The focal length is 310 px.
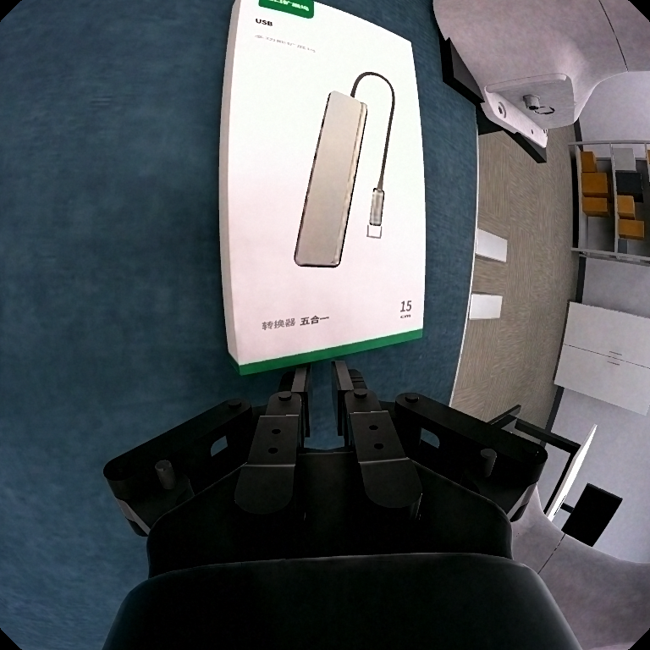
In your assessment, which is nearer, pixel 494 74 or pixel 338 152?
pixel 338 152

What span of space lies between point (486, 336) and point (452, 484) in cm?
182.4

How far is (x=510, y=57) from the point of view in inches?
5.70

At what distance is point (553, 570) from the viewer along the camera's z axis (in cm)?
13.5

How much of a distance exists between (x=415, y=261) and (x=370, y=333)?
0.050 meters

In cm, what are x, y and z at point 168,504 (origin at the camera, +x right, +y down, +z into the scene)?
(-4.1, 4.8, 6.4)

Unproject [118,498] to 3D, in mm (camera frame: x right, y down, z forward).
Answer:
(-58, 49, 62)

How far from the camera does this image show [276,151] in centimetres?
11.4

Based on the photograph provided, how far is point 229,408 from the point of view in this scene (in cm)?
10.4

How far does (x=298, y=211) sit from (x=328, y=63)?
0.084 metres

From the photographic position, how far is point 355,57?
0.393 ft

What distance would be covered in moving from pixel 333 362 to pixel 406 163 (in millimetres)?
116

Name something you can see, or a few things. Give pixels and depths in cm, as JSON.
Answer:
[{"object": "white box", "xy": [325, 231], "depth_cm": 13.4}]

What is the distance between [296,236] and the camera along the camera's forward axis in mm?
128

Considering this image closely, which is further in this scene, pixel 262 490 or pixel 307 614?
pixel 262 490

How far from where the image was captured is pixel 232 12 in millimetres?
96

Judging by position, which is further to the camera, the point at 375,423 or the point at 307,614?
the point at 375,423

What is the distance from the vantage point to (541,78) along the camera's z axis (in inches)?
5.59
